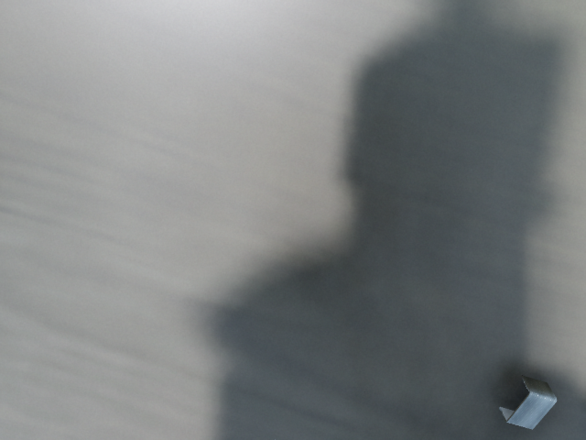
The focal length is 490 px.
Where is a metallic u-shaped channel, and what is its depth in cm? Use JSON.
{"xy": [530, 414], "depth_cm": 12.3}
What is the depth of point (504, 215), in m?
0.107
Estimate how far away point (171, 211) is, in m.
0.110
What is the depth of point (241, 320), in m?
0.122
